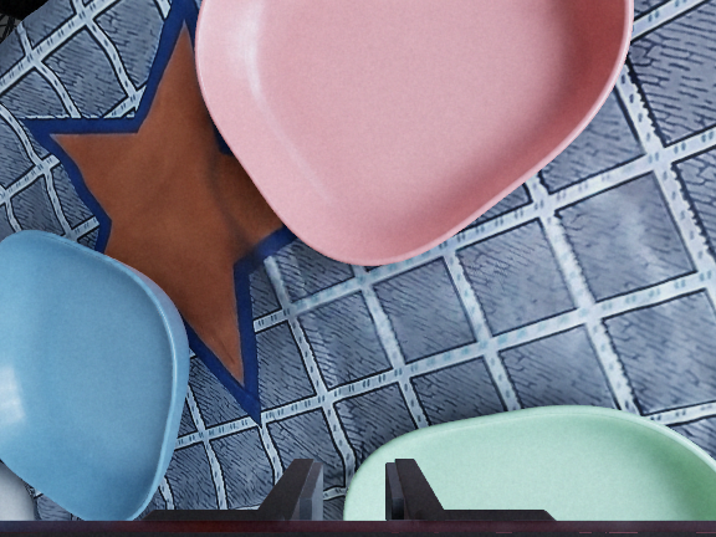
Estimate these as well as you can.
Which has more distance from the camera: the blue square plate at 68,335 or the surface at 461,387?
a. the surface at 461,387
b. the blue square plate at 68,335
b
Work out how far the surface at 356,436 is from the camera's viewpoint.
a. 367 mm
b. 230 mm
b
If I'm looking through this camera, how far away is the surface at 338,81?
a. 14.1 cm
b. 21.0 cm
b
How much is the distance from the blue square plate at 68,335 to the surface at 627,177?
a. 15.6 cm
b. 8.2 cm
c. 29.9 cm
c
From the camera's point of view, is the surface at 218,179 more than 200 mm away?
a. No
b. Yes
b
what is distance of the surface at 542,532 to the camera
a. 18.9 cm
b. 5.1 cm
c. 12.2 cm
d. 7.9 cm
d
